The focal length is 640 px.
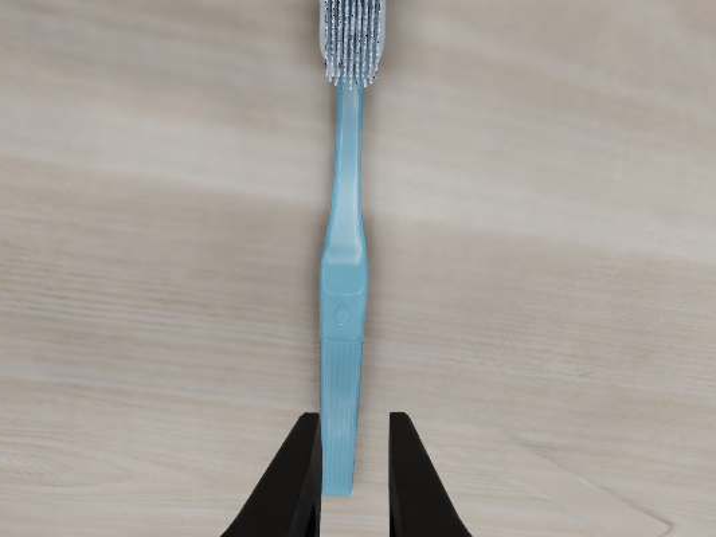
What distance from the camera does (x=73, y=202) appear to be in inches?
6.16

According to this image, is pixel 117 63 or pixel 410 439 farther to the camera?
pixel 117 63

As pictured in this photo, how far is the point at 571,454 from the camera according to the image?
0.716 ft

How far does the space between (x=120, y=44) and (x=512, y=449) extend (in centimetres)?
17.0

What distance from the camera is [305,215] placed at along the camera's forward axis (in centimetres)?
15.7

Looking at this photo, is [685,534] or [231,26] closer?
[231,26]

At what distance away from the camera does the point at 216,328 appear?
183 mm

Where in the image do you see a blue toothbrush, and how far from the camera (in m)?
(341,271), 0.160 m

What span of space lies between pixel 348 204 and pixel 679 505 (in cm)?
18.4

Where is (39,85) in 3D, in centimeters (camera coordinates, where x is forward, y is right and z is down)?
(13.8, -6.7, -3.9)

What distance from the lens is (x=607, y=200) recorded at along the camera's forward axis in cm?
15.2

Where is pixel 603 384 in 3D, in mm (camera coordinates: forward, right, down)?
(195, 75, 36)

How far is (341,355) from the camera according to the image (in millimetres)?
178

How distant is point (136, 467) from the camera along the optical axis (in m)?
0.23

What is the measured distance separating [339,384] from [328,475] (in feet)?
0.16

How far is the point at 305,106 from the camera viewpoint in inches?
5.47

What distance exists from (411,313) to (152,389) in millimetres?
86

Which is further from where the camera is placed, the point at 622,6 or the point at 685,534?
the point at 685,534
